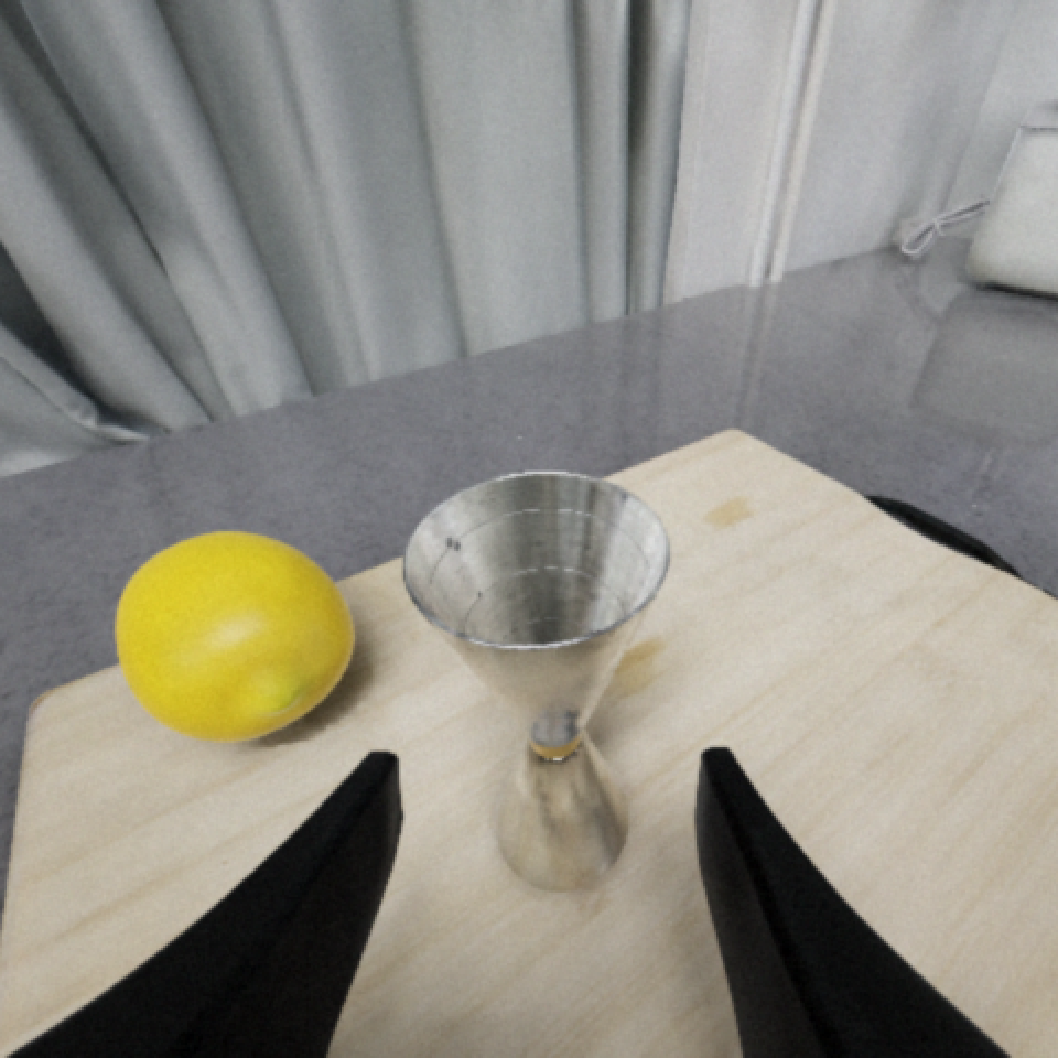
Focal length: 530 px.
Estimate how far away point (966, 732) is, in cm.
18.9
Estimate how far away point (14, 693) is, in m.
0.224
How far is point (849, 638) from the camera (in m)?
0.223
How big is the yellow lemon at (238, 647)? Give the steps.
True span ≈ 7.0 cm
Edge pixels: (185, 540), (279, 728)
Span in the image = √((279 - 185)² + (728 - 540)²) = 210 px
